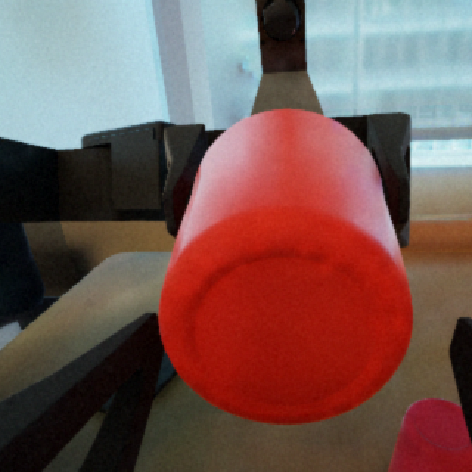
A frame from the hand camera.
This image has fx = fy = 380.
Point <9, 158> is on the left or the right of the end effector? left
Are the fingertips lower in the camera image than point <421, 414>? no
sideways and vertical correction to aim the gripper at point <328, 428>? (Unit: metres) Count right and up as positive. 0.030, -0.274
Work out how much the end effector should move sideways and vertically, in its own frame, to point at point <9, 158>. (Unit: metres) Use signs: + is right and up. -0.297, -0.056
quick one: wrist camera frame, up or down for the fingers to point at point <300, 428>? down
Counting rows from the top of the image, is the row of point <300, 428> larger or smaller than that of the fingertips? larger
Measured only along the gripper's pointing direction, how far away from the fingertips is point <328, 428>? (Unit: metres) 0.140
